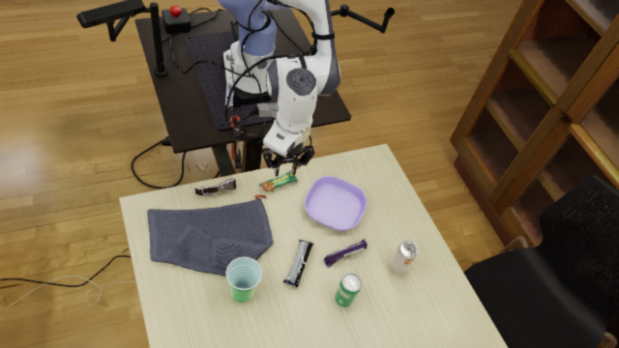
depth from camera for the green cup
In meters, please. Just the number.
Answer: 1.41
Would you mind estimating how wide the green cup is in meters? Just the number.
Answer: 0.09
the purple container at [339, 194] how wide
In meters, please. Just the number.
Answer: 0.18
